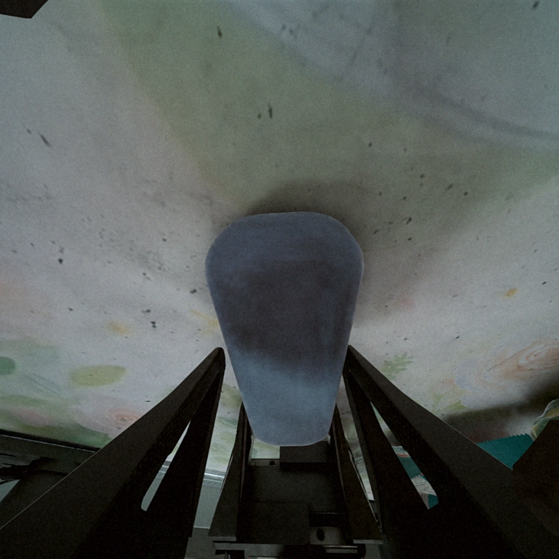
Input: Robot, how far are your fingertips from pixel [1, 136]?
A) 70 millimetres
B) 147 millimetres
Output: B
Input: From the fingertips, how far forward (along the gripper axis) is pixel [147, 157]?
Output: 16 millimetres
Input: From the wrist cam's point of view, where is pixel [147, 157] relative to the gripper's aim, horizontally and vertically?
A) right: 54 millimetres and up: 94 millimetres
B) left: 54 millimetres and up: 94 millimetres
C) right: 54 millimetres and down: 94 millimetres
D) left: 54 millimetres and down: 94 millimetres
Output: B
Input: Find the depth of pixel [497, 338].
A) 115 millimetres
B) 178 millimetres
Output: A
Input: What lateral offset do the fingertips have to make up to be aligned with pixel [497, 338]?
A) left: 147 millimetres
B) right: 147 millimetres
Output: B
